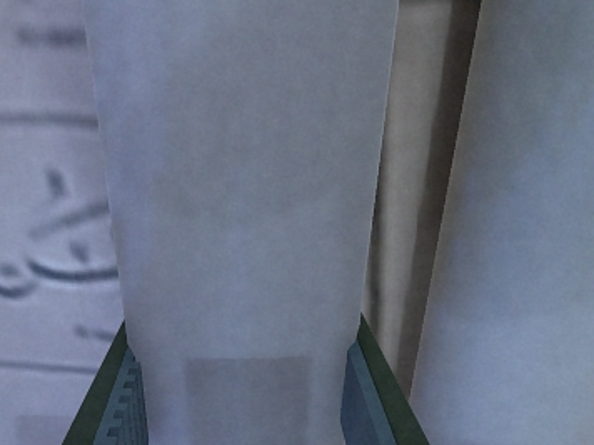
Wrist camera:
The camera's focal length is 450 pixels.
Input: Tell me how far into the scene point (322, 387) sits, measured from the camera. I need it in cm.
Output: 10.5 cm
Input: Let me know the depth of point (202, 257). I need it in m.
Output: 0.082 m
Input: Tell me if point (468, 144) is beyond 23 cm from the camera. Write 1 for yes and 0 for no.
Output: 0
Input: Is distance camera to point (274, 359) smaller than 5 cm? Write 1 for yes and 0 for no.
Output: 0
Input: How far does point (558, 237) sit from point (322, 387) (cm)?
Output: 6.3 cm
